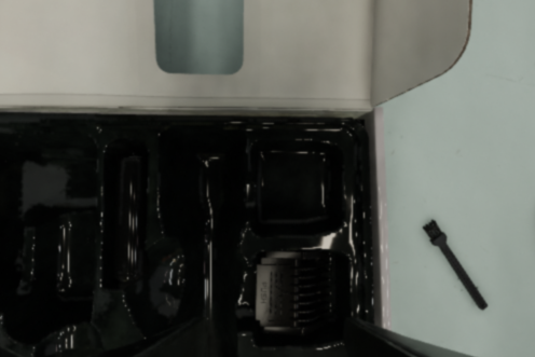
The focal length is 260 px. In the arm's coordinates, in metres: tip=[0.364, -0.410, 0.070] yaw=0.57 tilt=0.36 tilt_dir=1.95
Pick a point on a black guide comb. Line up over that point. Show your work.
Black guide comb: pixel (274, 286)
Going straight down, the gripper lands at: (269, 276)
Offset right in the picture ≈ 0.003 m
Offset up in the picture ≈ -0.005 m
Picture right, in the arm's axes = (cos(yaw), sin(yaw)) = (cos(0.57), sin(0.57)) = (0.842, 0.540)
Picture up, in the arm's axes = (-sin(yaw), cos(yaw)) = (-0.540, 0.842)
Move = offset right × picture right + offset up × picture up = 0.003 × (0.842, 0.540) + (-0.005) × (-0.540, 0.842) = (0.005, -0.003) m
Target = tip + move = (0.364, -0.410) + (0.005, -0.003) = (0.369, -0.413) m
Length of the move = √(0.005² + (-0.003)²) = 0.006 m
Already lined up (within 0.02 m)? 0.006 < 0.02, so yes
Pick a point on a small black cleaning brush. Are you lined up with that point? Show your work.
Small black cleaning brush: pixel (456, 265)
Going straight down, the gripper lands at: (269, 276)
Offset right in the picture ≈ 0.151 m
Offset up in the picture ≈ -0.013 m (as if seen from straight overhead; perspective puts the point's pixel above the landing spot)
Picture right, in the arm's axes = (cos(yaw), sin(yaw)) = (cos(0.57), sin(0.57)) = (0.842, 0.540)
Picture up, in the arm's axes = (-sin(yaw), cos(yaw)) = (-0.540, 0.842)
Move = offset right × picture right + offset up × picture up = 0.151 × (0.842, 0.540) + (-0.013) × (-0.540, 0.842) = (0.134, 0.071) m
Target = tip + move = (0.364, -0.410) + (0.134, 0.071) = (0.498, -0.339) m
Length of the move = √(0.134² + 0.071²) = 0.152 m
Lined up (within 0.02 m)? 0.152 ≥ 0.02, so no
